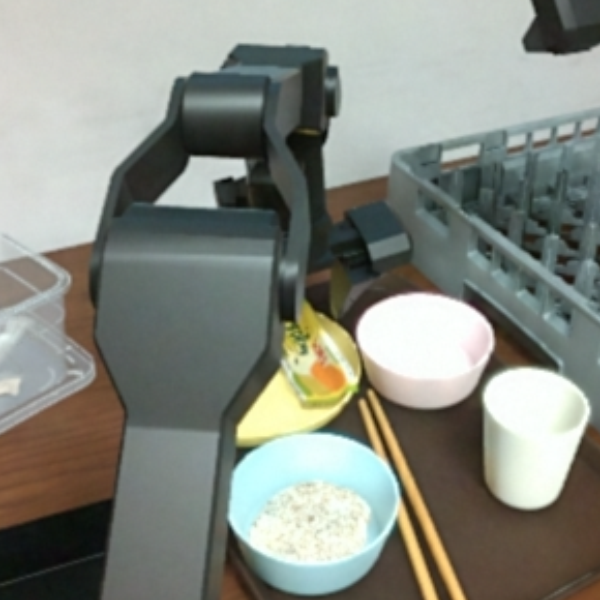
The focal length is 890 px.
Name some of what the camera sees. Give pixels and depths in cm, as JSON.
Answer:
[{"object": "pale pink bowl", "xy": [443, 338], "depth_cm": 83.1}, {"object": "white cup", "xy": [553, 416], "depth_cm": 68.3}, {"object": "light blue bowl", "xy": [298, 458], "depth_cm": 67.9}]

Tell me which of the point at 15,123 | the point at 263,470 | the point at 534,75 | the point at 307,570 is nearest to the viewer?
the point at 307,570

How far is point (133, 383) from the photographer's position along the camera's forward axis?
0.344 meters

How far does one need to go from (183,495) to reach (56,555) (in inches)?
13.54

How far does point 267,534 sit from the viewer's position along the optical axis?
2.129 ft

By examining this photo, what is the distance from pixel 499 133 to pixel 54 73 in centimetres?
49.7

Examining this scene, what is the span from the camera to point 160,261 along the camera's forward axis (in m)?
0.347

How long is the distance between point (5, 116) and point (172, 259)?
2.033 ft

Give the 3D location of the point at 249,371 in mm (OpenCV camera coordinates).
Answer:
(-19, 27, 340)

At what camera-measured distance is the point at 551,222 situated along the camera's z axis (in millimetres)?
903

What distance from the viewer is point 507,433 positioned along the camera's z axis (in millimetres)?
626

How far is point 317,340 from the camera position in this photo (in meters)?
0.809

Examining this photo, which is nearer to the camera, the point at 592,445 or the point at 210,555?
the point at 210,555

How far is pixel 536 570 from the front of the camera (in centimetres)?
62.7

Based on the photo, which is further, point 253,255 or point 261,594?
point 261,594

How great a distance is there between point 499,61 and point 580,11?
0.619 metres

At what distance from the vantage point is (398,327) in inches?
32.70

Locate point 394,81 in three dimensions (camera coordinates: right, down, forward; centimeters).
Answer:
(11.6, -27.0, 107.4)
